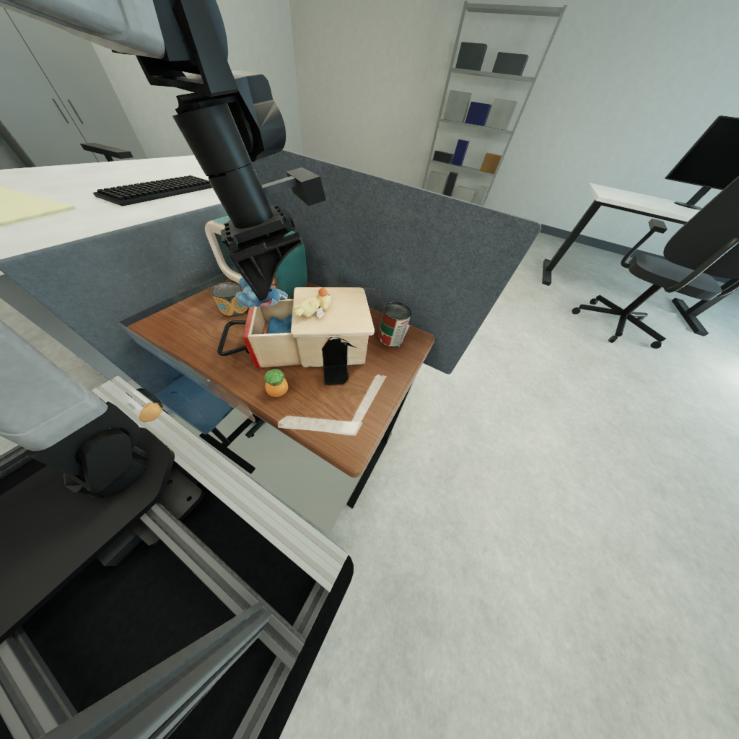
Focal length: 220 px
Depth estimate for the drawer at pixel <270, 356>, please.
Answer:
Approximately 0.430 m.
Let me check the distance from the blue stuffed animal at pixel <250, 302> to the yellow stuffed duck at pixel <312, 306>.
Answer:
Approximately 0.099 m.
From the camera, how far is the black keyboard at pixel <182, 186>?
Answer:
Approximately 0.837 m.
